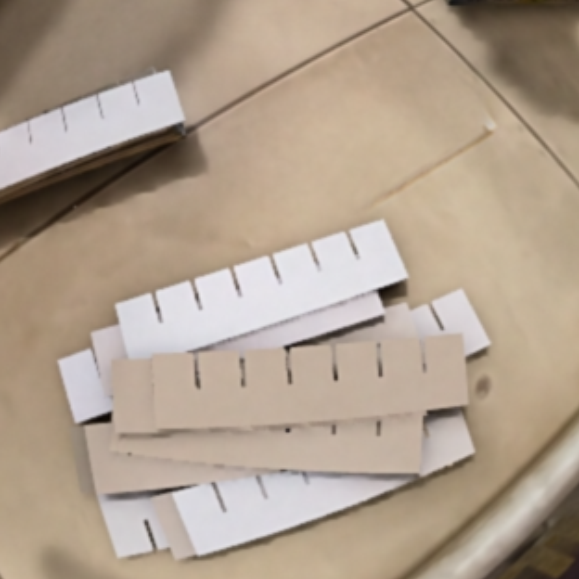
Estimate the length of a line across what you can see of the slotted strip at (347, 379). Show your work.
Physical span ≈ 14.2 cm
Edges: (154, 393), (465, 372)
Span in pixels = √((465 - 154)² + (393 - 372)²) = 312 px
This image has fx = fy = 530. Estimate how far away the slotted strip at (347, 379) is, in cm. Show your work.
Depth = focal length × physical span / span in pixels = 530 × 14.2 / 312 = 24.1 cm
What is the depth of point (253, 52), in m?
0.312
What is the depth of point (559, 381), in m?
0.265
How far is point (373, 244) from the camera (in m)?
0.267
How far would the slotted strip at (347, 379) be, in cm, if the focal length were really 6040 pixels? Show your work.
Depth = focal length × physical span / span in pixels = 6040 × 14.2 / 312 = 274.9 cm
